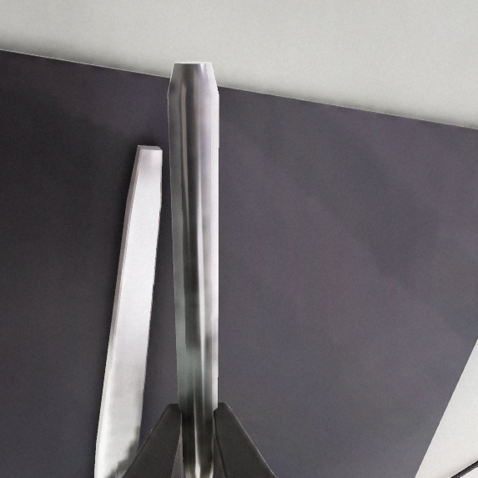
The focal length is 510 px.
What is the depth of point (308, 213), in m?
0.16
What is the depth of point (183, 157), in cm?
8.1
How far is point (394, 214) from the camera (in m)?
0.17
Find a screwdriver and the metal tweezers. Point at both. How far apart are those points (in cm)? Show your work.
Screwdriver: at (196, 155), depth ≈ 8.1 cm
Metal tweezers: at (113, 437), depth ≈ 16.8 cm
Difference across the image ≈ 8.2 cm
Depth difference = 16.8 - 8.1 = 8.7 cm
Total distance = sqrt(difference across the image^2 + depth difference^2) = sqrt(8.2^2 + 8.7^2) = 12.0 cm
